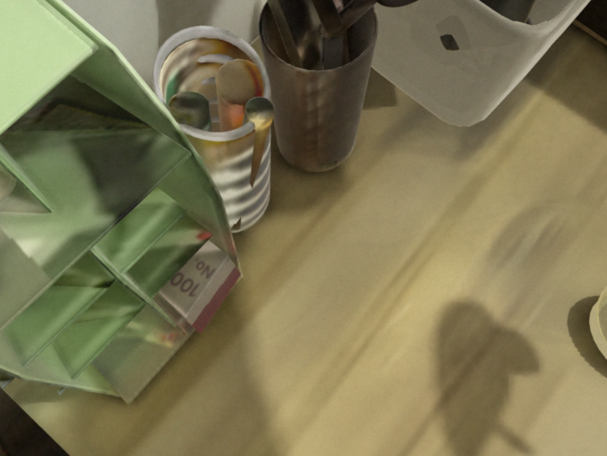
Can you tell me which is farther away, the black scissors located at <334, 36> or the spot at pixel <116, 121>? the black scissors located at <334, 36>
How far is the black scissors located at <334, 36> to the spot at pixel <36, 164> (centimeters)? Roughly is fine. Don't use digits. seventeen centimetres
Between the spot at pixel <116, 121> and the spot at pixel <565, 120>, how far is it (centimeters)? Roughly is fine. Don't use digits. thirty-one centimetres
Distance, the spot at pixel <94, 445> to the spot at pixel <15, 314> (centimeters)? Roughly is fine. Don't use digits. nineteen centimetres
